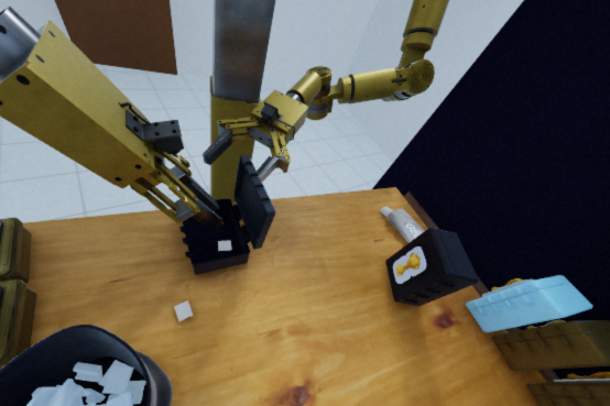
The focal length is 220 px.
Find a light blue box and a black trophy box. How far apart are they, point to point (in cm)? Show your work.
Light blue box: at (530, 297), depth ≈ 34.8 cm
Black trophy box: at (249, 198), depth ≈ 36.1 cm
Offset in the image plane ≈ 47.9 cm
Depth offset = 36.1 - 34.8 = 1.3 cm
Distance = √(offset in the image plane² + depth offset²) = √(47.9² + 1.3²) = 47.9 cm
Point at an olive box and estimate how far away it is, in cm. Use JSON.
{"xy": [595, 403], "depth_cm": 29.8}
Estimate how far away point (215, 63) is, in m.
0.602
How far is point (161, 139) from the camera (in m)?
0.210
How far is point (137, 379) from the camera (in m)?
0.208
